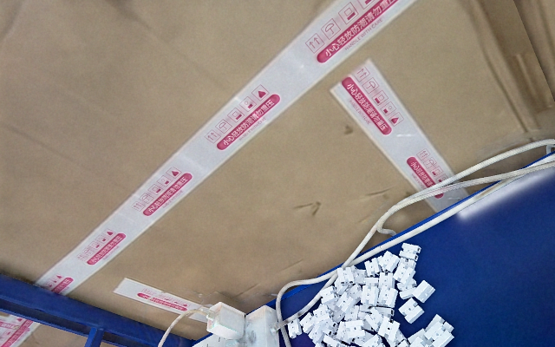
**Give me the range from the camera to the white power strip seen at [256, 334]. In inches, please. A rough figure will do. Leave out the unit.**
18

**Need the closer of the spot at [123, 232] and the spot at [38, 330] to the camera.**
spot at [123, 232]

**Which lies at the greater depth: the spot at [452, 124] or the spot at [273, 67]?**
spot at [452, 124]

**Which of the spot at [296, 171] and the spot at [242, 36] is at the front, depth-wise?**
spot at [242, 36]

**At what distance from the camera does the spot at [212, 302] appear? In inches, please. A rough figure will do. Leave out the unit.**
20

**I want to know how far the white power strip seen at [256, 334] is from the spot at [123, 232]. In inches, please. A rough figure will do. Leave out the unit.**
9

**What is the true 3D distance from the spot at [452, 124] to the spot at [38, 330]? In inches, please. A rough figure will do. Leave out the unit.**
26

